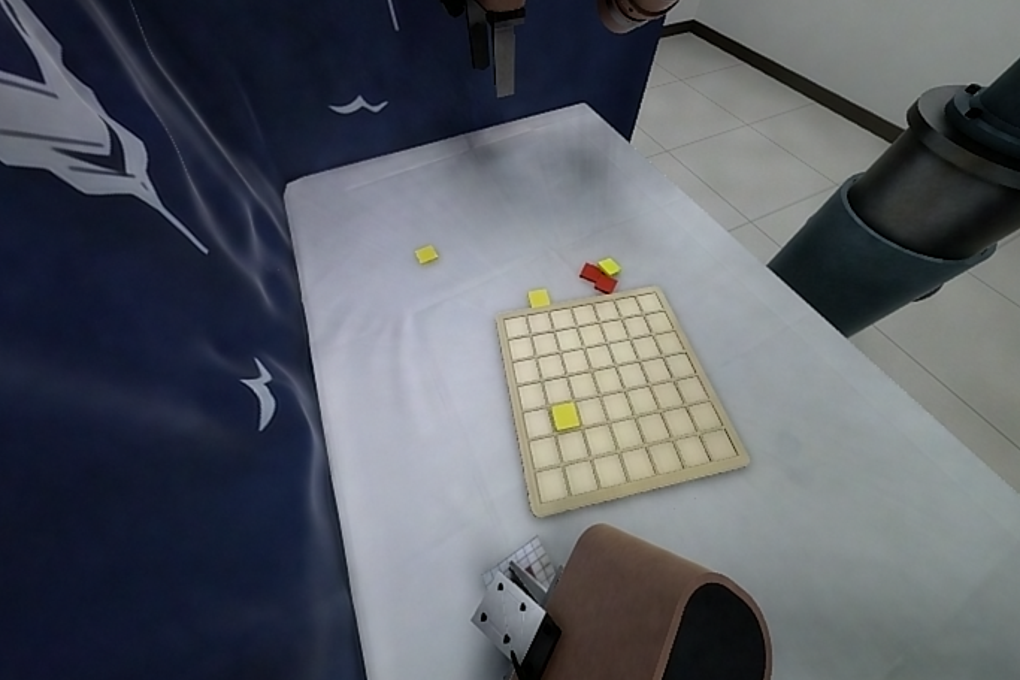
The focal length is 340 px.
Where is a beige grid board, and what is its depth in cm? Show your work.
Pixel: (584, 350)
Edges: (593, 297), (641, 491)
Apparent size = sqrt((641 - 593)**2 + (491 - 297)**2) = 200 px
Actual size ~ 22.2 cm
Distance = focal length * actual size / apparent size = 340 * 22.2 / 200 = 37.7 cm
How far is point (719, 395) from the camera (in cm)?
38.7
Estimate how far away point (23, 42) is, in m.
0.17
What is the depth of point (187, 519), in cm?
17.8
